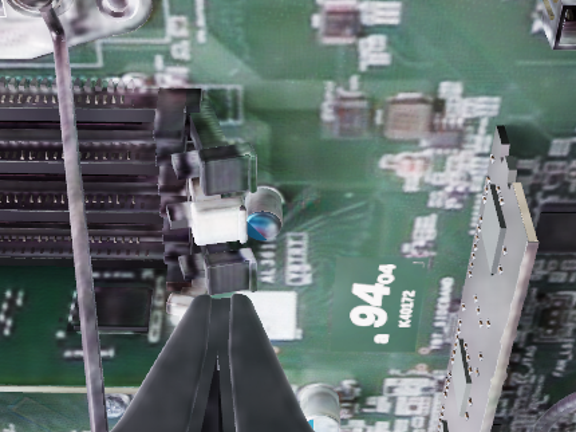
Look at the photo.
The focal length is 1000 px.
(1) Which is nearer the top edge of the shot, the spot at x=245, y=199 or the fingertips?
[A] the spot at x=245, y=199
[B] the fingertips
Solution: A
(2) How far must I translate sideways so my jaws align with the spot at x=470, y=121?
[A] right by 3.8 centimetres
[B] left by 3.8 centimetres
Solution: A
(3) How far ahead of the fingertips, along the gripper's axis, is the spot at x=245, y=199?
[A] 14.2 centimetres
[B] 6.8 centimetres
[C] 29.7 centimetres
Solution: B
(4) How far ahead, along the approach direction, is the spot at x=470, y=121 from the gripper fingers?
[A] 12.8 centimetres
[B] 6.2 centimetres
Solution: B
